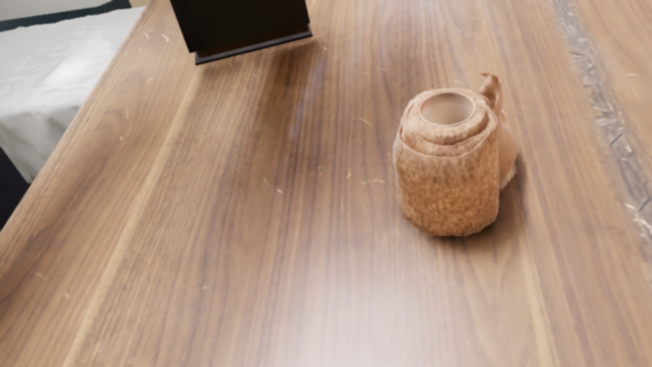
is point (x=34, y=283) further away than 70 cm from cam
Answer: no
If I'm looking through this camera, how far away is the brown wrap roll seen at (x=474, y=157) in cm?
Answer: ~33.5 cm
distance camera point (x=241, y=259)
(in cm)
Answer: ~39.9 cm
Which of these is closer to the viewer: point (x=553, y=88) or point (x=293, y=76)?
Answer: point (x=553, y=88)
